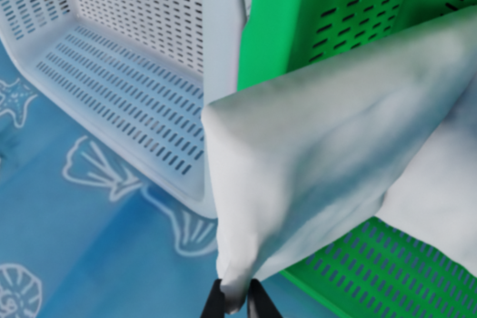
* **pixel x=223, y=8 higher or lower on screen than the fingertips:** higher
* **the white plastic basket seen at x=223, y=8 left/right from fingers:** 0.5 centimeters left
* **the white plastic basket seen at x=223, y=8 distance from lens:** 11.0 centimeters
